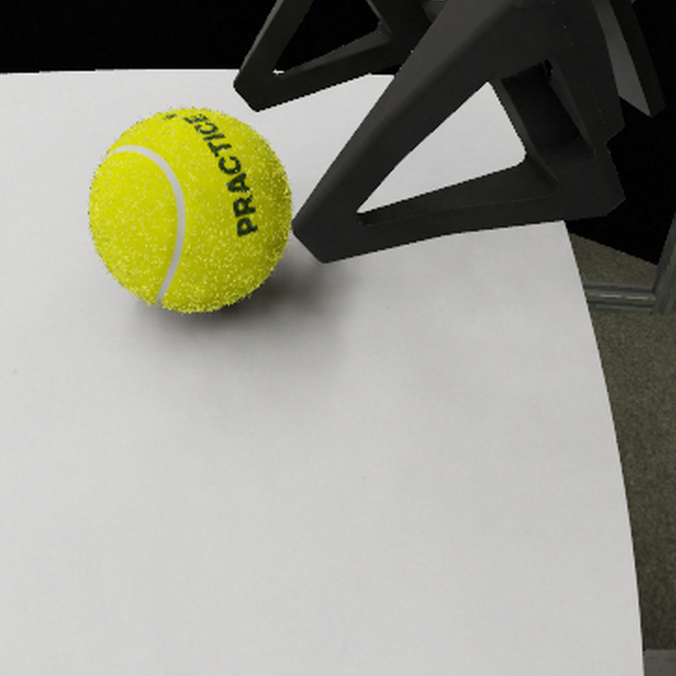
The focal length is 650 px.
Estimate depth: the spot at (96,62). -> ~1208 millimeters.
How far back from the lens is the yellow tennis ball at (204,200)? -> ~172 millimeters.
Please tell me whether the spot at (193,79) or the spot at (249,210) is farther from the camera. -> The spot at (193,79).
